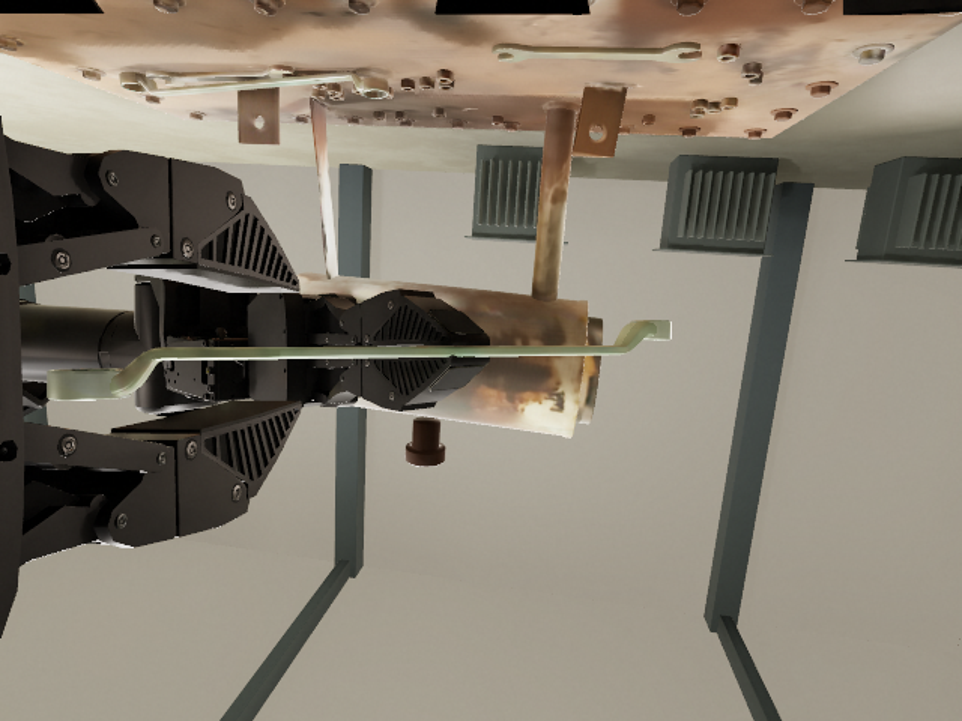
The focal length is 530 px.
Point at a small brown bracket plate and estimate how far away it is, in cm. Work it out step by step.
Position in the image: (266, 135)
Opposite edges: (237, 116), (279, 116)
Span in the image = 279 - 237 = 42 px
Actual span ≈ 4.6 cm
Distance from the camera = focal length · actual span / span in the image = 530 · 4.6 / 42 = 58.0 cm
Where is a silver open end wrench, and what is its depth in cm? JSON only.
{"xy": [513, 50], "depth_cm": 41.3}
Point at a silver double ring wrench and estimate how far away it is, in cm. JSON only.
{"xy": [146, 84], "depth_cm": 54.3}
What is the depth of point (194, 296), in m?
0.438
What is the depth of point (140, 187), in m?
0.115
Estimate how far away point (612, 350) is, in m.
0.282
